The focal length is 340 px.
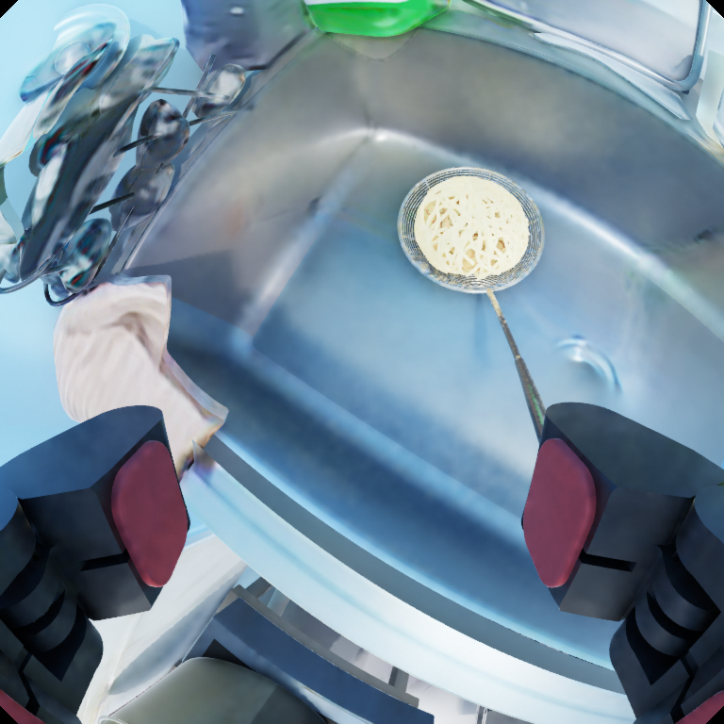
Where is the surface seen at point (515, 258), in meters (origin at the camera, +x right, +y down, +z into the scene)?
(0.173, -0.116, 0.350)

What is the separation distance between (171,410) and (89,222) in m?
0.176

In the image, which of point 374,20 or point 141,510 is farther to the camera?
point 374,20

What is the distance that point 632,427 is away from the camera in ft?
0.232

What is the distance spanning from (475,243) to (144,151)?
0.341 meters

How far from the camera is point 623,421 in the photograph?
75 mm

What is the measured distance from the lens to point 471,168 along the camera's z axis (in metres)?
0.380

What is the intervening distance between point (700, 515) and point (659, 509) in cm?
1.1

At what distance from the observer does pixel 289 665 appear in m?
0.456

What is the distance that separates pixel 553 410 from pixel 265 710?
0.655 m

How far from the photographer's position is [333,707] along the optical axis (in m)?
0.398

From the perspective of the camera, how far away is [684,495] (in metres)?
0.041

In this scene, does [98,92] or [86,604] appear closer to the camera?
[86,604]

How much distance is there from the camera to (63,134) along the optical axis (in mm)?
142

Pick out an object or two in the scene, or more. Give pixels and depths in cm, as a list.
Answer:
- wire strainer (532,403): 23.1 cm
- noodles (463,211): 34.8 cm

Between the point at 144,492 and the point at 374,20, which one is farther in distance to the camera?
the point at 374,20

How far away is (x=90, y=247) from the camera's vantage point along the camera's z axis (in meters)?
0.211

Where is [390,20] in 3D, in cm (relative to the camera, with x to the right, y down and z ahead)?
(2.8, -33.1, 21.5)
